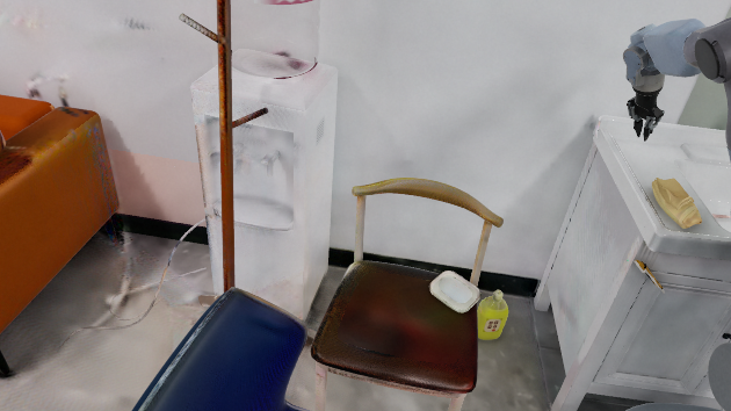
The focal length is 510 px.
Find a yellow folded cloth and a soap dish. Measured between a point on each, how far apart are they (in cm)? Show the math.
Yellow folded cloth: pixel (663, 188), depth: about 126.2 cm
Soap dish: pixel (465, 308), depth: about 133.9 cm
Gap across the image: about 58.1 cm
Depth gap = 133.9 - 126.2 = 7.7 cm
Distance = sqrt(gap across the image^2 + depth gap^2) = sqrt(58.1^2 + 7.7^2) = 58.6 cm
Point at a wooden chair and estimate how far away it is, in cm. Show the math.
Position in the image: (439, 350)
Edges: (336, 288), (477, 325)
Size in the image = sqrt((477 - 336)^2 + (325 - 288)^2) = 146 px
True size: about 38.2 cm
Depth = focal length * true size / size in the image = 510 * 38.2 / 146 = 133.4 cm
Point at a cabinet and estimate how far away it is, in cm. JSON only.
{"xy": [663, 327], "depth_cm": 133.4}
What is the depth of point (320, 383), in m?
1.256
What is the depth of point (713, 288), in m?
1.245
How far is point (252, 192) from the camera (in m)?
1.539
